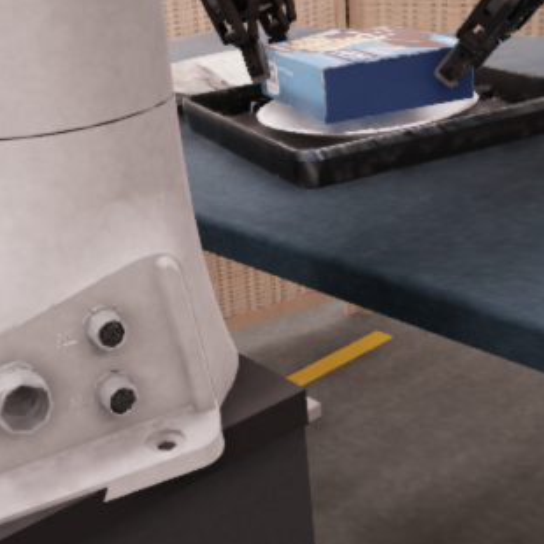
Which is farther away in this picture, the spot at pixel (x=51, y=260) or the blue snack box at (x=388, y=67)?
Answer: The blue snack box at (x=388, y=67).
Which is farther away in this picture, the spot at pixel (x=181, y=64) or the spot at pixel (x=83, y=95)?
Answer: The spot at pixel (x=181, y=64).
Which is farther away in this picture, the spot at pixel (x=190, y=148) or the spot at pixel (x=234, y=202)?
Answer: The spot at pixel (x=190, y=148).
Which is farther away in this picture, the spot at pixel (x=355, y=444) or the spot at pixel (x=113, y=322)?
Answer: The spot at pixel (x=355, y=444).
